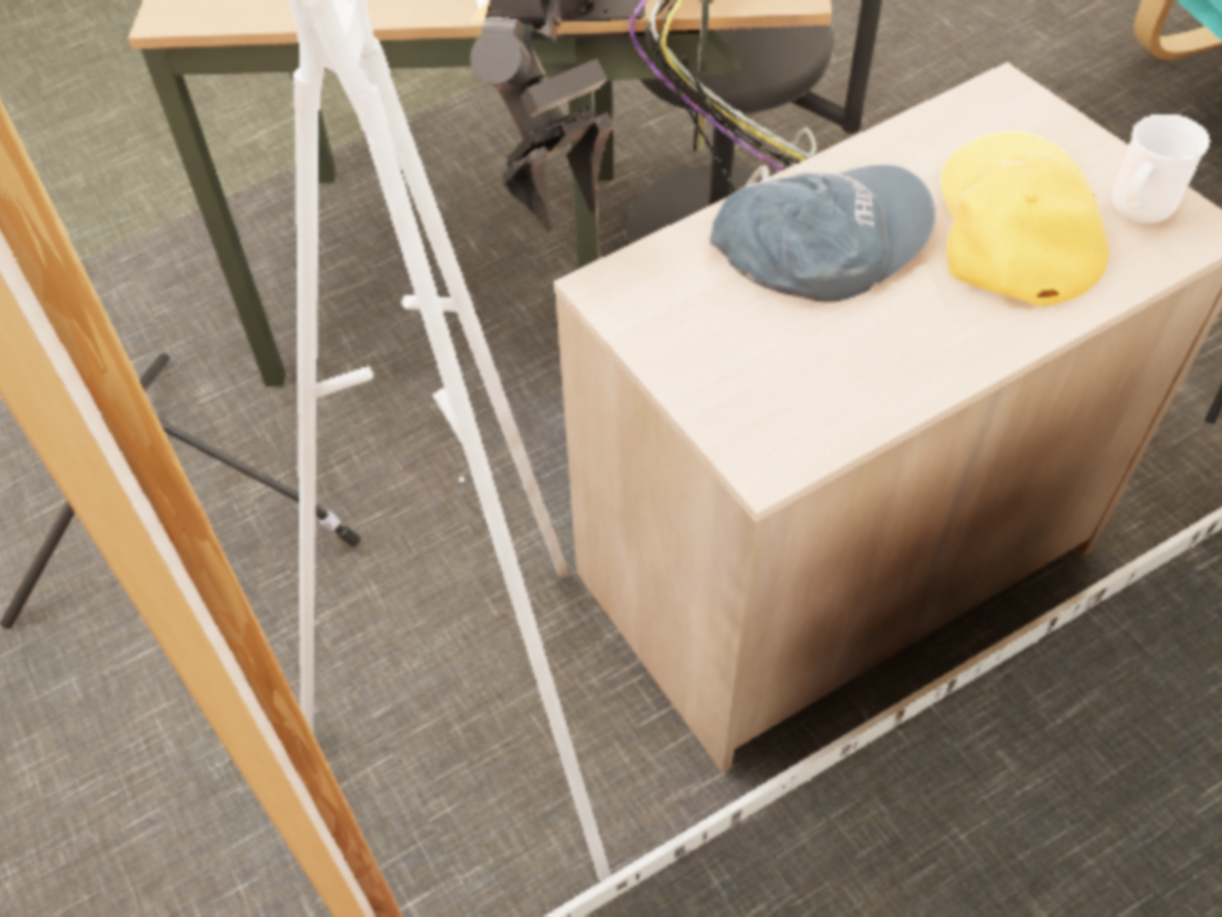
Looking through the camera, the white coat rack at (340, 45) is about 91 cm away.
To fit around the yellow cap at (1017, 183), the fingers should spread 17 cm.
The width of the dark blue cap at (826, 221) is 16 cm.
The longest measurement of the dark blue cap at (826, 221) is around 25 cm.
